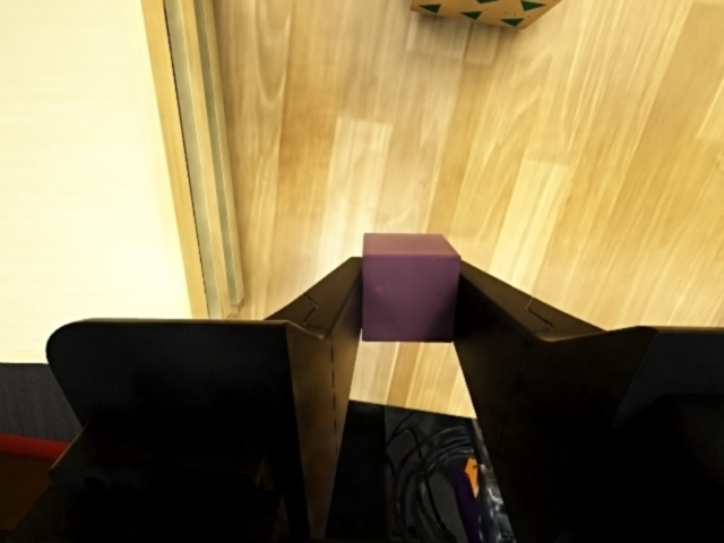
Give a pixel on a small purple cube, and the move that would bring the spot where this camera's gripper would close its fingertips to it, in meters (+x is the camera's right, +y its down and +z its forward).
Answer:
(410, 261), offset (0.001, -0.003, -0.023)

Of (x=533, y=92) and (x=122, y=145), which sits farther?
(x=533, y=92)

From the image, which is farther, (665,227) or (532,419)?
(665,227)

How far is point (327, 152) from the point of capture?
181 mm

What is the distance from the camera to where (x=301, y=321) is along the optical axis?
0.067 m

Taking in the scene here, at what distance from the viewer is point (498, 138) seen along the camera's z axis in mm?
178

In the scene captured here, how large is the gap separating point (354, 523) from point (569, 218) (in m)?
0.367

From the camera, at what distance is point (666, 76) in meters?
0.168

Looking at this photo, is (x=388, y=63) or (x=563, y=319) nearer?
(x=563, y=319)

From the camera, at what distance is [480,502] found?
326mm

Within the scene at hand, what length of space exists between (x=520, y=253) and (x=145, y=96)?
183 millimetres

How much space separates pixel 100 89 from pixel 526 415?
0.154 meters

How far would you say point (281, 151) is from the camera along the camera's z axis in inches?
7.13

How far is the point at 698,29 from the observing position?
0.162 m

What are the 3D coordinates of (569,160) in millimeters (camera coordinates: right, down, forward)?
(104, -56, 181)

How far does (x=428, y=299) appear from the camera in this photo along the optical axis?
0.095 metres

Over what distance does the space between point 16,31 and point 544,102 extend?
0.205 metres

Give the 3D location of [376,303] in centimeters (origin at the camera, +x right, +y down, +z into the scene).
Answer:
(0.4, 0.9, 9.6)
